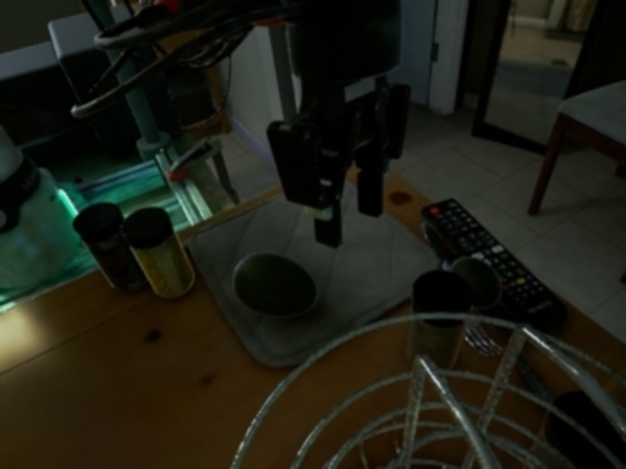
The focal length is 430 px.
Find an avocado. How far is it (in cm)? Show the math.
Pixel: (264, 282)
Opposite edges: (232, 284), (316, 284)
Span in the image = 316 - 232 = 84 px
Actual span ≈ 7.6 cm
Depth = focal length × actual span / span in the image = 430 × 7.6 / 84 = 38.9 cm
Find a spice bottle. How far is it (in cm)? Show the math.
Pixel: (173, 264)
Opposite edges: (146, 274), (186, 257)
Span in the image = √((186 - 146)² + (274 - 257)²) = 43 px
Actual span ≈ 4.1 cm
Depth = focal length × actual span / span in the image = 430 × 4.1 / 43 = 41.0 cm
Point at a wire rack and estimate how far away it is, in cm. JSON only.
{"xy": [466, 430], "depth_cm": 8.2}
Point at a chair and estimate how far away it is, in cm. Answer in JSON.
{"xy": [588, 111], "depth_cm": 134.4}
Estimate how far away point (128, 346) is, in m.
0.414
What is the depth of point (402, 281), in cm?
43.1
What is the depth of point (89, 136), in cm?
91.0
